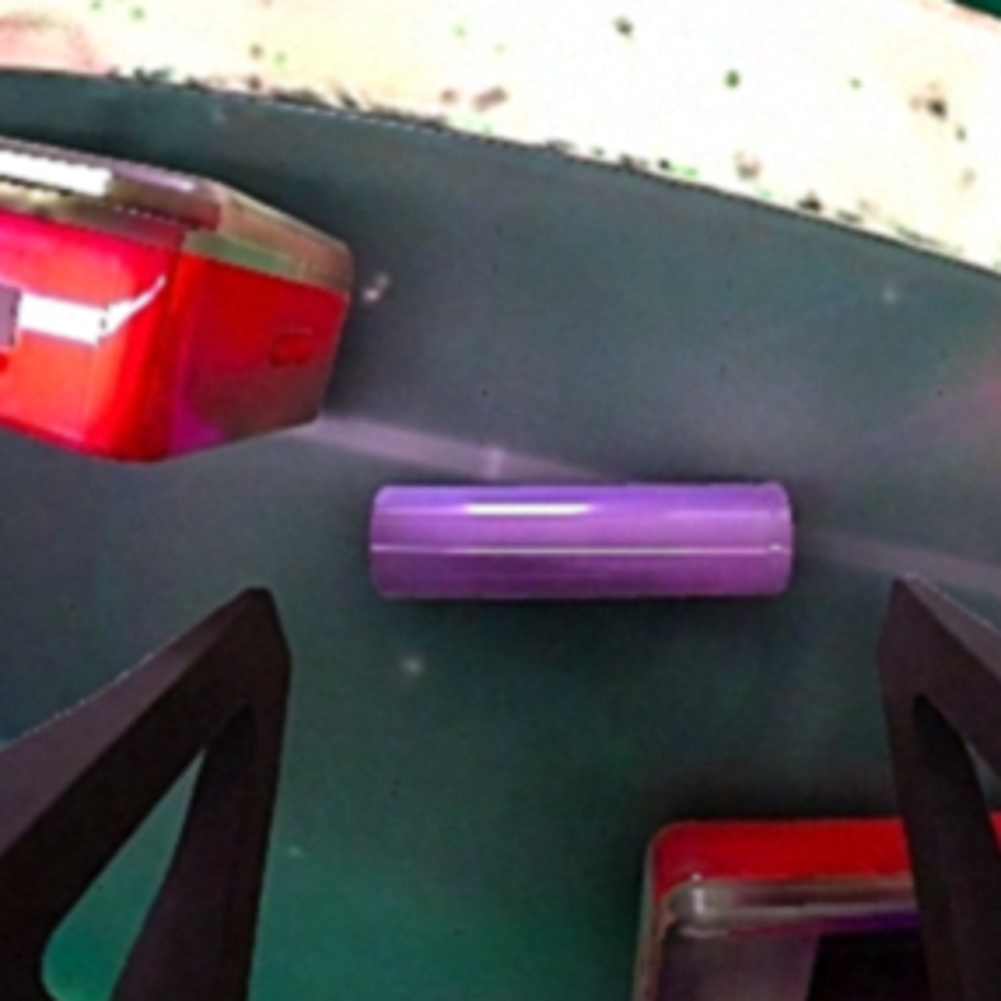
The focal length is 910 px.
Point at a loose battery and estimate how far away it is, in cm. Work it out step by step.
Position in the image: (701, 558)
Edges: (371, 543), (790, 539)
Span in pixels = sqrt((790 - 371)**2 + (543 - 539)**2) = 419 px
True span ~ 6.4 cm
Distance from the camera = focal length * true span / span in pixels = 910 * 6.4 / 419 = 13.9 cm
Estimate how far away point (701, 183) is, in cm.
14.7
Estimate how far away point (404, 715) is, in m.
0.158
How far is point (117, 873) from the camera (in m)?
0.162
